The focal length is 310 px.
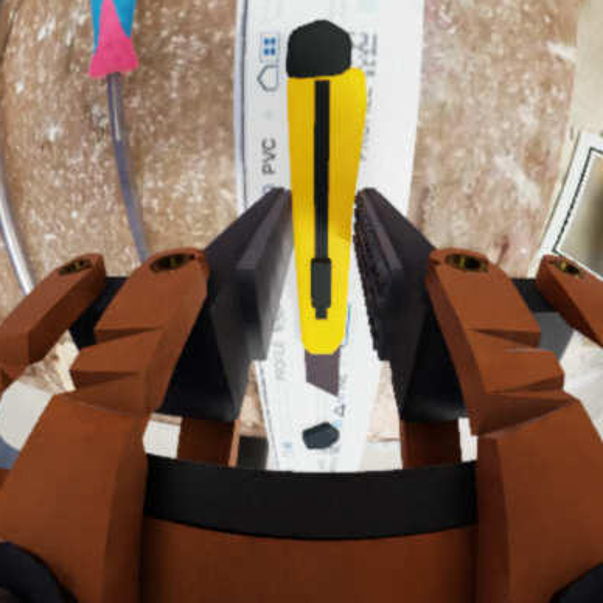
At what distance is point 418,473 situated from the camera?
0.02m

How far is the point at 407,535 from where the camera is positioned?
0.01 m

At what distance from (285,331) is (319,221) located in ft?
0.26

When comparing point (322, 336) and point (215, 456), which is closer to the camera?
point (215, 456)

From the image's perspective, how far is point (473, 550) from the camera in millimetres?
13

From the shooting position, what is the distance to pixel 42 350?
2.9 cm

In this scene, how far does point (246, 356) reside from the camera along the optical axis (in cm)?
5.6

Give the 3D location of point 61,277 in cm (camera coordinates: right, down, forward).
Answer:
(-3.7, -0.3, 3.8)

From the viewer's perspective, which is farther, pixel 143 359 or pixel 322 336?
pixel 322 336

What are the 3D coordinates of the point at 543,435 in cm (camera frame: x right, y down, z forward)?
(1.5, 0.9, 1.5)

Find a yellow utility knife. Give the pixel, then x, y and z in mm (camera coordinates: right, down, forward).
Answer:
[327, 120], at (7, -55, 84)

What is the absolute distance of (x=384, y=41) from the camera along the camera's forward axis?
0.09 metres

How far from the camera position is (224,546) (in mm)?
15

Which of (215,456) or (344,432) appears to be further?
(344,432)

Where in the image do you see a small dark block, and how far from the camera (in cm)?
(330, 437), 20.7 cm

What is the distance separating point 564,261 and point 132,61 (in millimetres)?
193

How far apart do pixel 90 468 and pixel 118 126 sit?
18.2 centimetres

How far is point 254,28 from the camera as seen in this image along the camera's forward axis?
9.0 centimetres

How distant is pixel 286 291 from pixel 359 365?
0.06 meters
